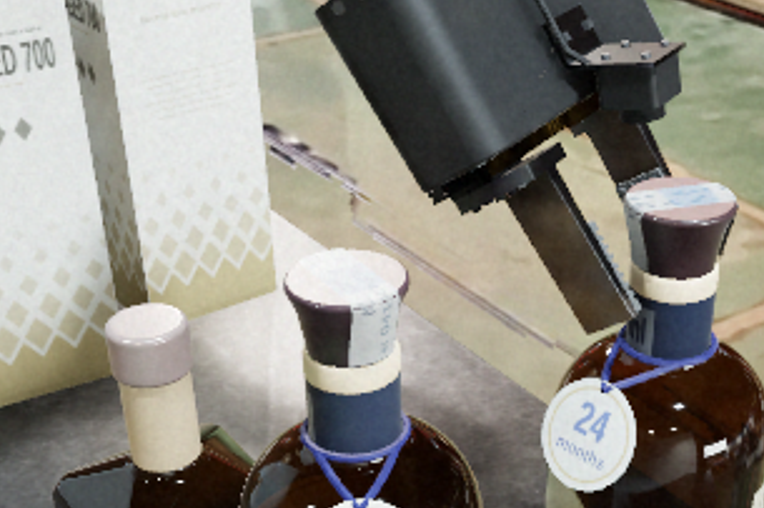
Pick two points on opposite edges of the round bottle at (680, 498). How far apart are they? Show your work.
Physical size ≈ 9.0 cm
Opposite edges: (546, 495), (763, 500)
Size in pixels = √((763 - 546)² + (500 - 495)²) = 217 px
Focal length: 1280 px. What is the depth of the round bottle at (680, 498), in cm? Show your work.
Distance = focal length · physical size / size in pixels = 1280 · 9.0 / 217 = 53.1 cm
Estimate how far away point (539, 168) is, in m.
0.449
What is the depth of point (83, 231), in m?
0.780
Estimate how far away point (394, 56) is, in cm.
43.2
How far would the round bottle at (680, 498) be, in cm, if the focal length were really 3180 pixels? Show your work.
Distance = focal length · physical size / size in pixels = 3180 · 9.0 / 217 = 131.9 cm
